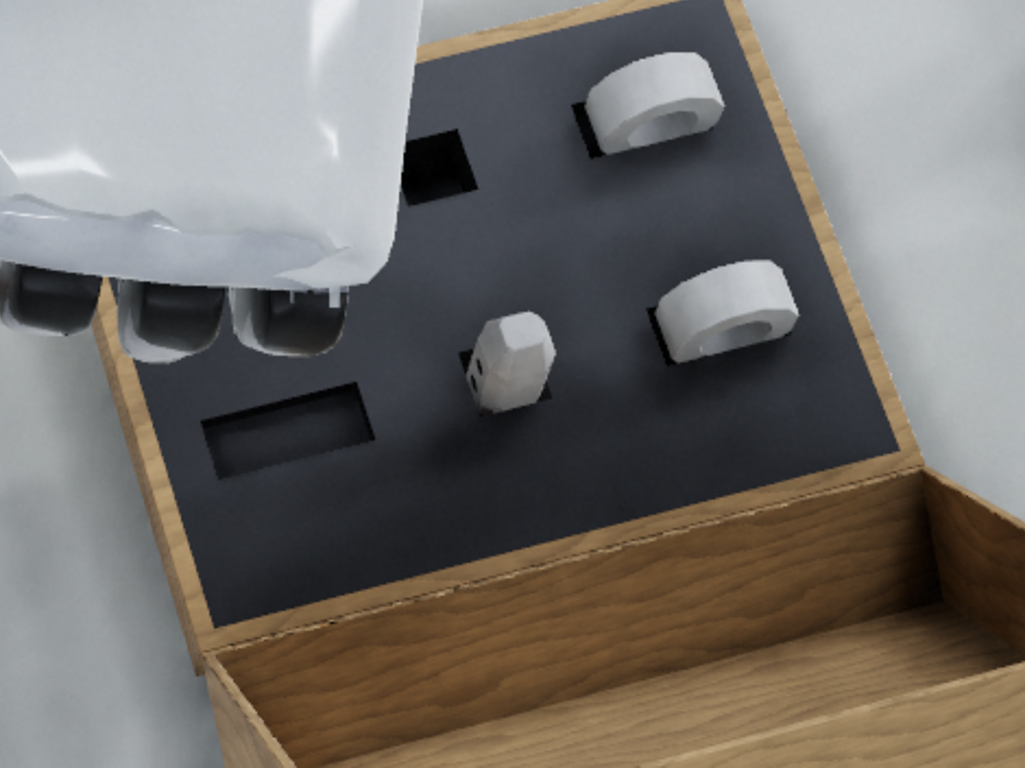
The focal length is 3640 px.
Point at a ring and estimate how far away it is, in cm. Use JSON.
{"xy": [690, 313], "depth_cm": 72.9}
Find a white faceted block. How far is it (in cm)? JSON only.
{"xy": [515, 354], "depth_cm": 71.5}
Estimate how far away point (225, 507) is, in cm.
72.5
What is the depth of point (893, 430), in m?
0.735
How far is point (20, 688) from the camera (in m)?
0.726
